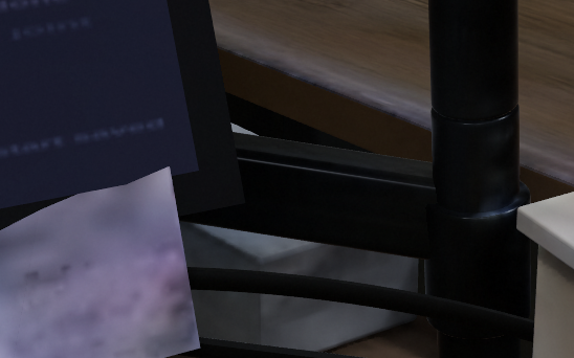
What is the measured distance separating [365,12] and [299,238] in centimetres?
27.3

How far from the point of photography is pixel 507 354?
2.684 feet

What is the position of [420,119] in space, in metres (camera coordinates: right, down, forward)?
(0.063, -0.028, 0.915)

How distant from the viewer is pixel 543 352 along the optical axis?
0.625 m

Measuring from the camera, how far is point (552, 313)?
614 millimetres

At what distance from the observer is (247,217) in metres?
0.805

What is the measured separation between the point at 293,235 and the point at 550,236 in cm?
22.5

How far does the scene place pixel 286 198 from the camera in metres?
0.801

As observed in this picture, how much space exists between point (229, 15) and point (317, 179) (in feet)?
0.889

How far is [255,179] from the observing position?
31.51 inches

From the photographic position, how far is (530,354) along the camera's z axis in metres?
1.822

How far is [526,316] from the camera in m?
0.814

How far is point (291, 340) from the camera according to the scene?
874 mm

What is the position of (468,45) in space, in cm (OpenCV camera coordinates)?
(7.1, -5.2, 75.5)

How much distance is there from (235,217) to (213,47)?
119 mm

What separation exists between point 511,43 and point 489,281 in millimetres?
101

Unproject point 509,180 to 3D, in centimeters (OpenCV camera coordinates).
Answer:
(9.1, 0.1, 78.5)
